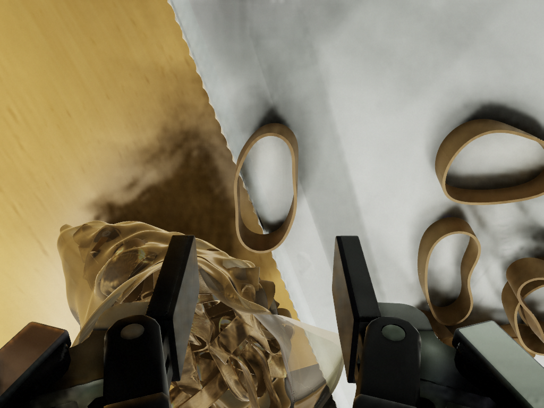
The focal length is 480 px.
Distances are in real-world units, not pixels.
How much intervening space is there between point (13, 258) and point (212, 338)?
238mm

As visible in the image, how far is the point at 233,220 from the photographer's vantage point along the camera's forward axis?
15.52 inches

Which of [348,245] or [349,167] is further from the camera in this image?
[349,167]

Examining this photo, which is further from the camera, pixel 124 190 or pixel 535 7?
pixel 124 190

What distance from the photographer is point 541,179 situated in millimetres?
200

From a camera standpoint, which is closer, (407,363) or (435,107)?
(407,363)

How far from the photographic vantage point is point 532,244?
0.724 ft

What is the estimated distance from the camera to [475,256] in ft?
0.693

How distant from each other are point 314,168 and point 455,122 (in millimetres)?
59

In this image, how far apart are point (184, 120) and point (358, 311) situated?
0.878 ft

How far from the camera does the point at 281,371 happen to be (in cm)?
30.0

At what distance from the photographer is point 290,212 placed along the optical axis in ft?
0.655

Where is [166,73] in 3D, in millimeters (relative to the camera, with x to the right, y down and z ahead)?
(-74, -91, 337)

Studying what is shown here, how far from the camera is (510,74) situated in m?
0.183

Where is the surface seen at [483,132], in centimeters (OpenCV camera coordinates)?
(8.0, -2.7, 18.2)

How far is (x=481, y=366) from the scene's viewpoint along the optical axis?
3.77 inches

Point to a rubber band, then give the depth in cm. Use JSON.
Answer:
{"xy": [519, 272], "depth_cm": 19.1}

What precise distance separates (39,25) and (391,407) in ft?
1.095
